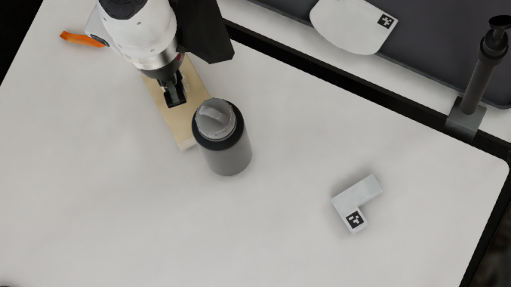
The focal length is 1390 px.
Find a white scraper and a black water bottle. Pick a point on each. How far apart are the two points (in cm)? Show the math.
White scraper: pixel (333, 13), depth ~ 210.1 cm
Black water bottle: pixel (235, 151), depth ~ 192.5 cm
Offset in the image plane ~ 25.6 cm
Depth offset = 210.1 - 192.5 = 17.6 cm
Total distance = sqrt(offset in the image plane**2 + depth offset**2) = sqrt(25.6**2 + 17.6**2) = 31.1 cm
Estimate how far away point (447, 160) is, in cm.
207.6
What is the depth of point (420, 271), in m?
2.048
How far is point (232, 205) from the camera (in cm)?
208.7
